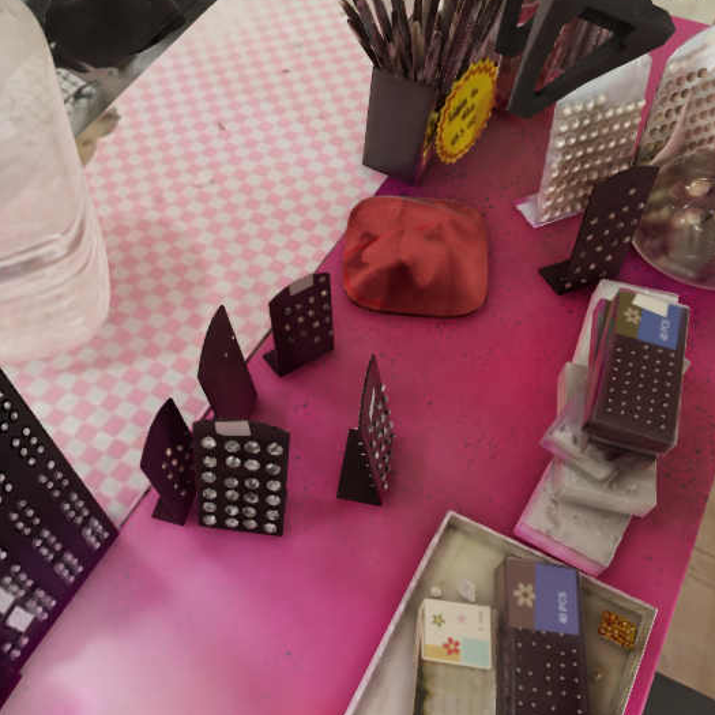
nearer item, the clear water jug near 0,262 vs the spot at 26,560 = spot at 26,560
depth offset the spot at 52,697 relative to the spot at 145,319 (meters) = -0.197
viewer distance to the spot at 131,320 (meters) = 0.588
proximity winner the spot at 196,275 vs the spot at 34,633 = spot at 34,633
